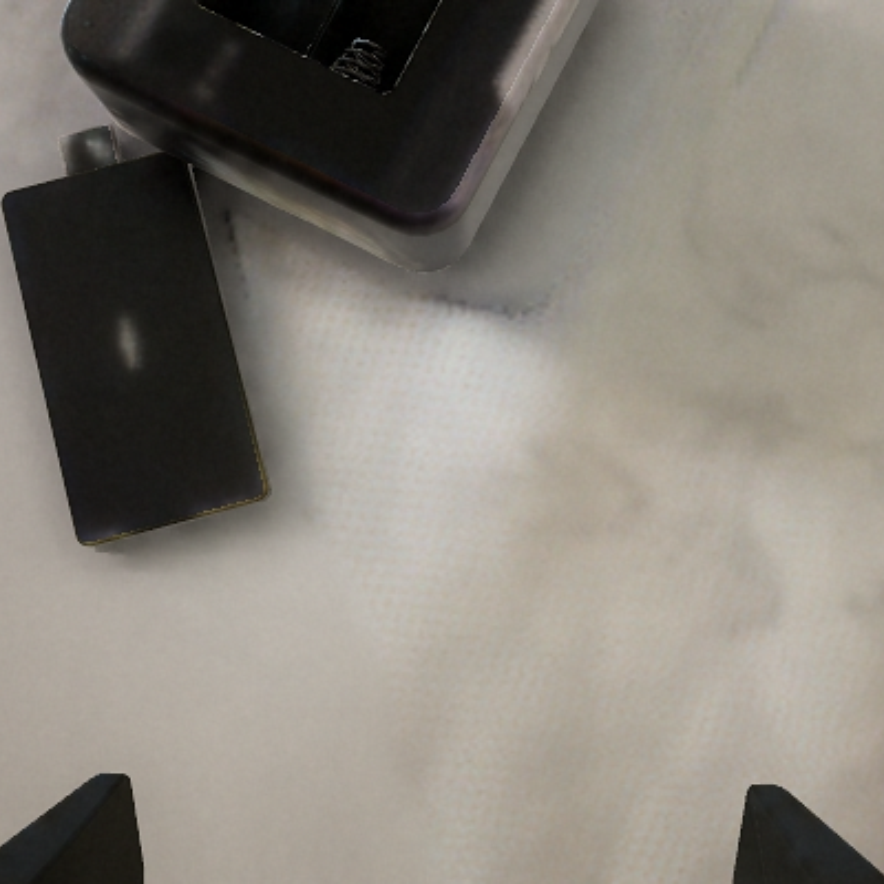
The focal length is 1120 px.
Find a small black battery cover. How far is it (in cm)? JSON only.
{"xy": [131, 250], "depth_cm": 17.1}
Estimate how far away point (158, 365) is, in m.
0.169
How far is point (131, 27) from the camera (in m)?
0.150
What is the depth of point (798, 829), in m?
0.091
